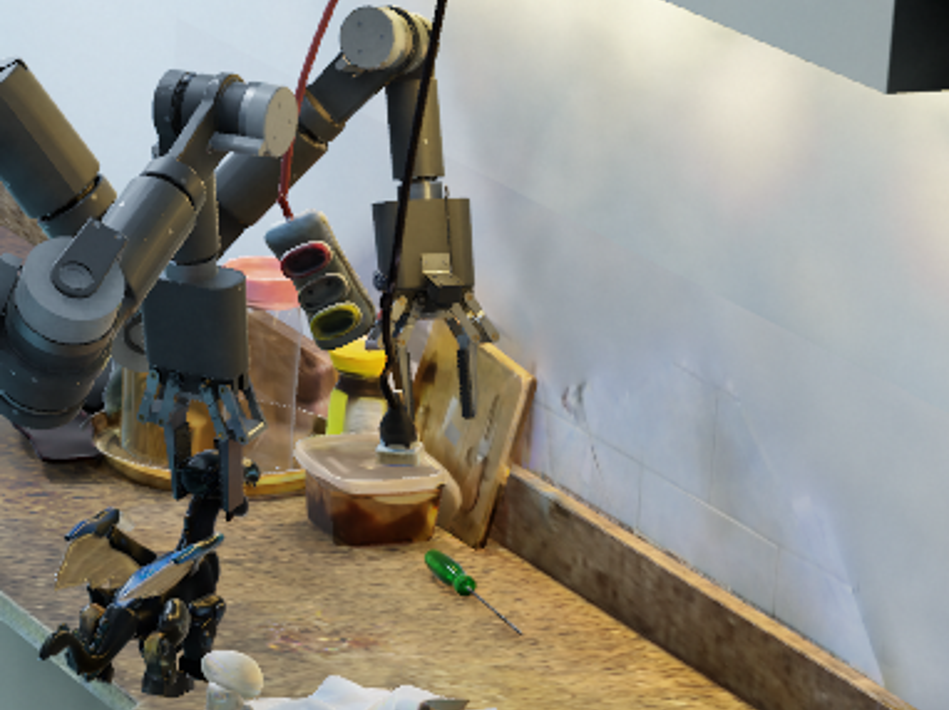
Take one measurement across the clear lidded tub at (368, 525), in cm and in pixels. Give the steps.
Real size: about 12.9 cm
Edges: (306, 504), (436, 523)
Size in the image = sqrt((436 - 306)^2 + (523 - 504)^2) = 131 px
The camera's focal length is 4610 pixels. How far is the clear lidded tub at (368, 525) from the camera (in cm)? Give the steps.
Depth = focal length * real size / size in the image = 4610 * 12.9 / 131 = 454.0 cm
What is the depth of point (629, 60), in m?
4.094
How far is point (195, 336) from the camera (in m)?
3.695
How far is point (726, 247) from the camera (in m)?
3.990
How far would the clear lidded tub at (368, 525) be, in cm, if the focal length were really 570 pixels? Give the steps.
Depth = focal length * real size / size in the image = 570 * 12.9 / 131 = 56.1 cm
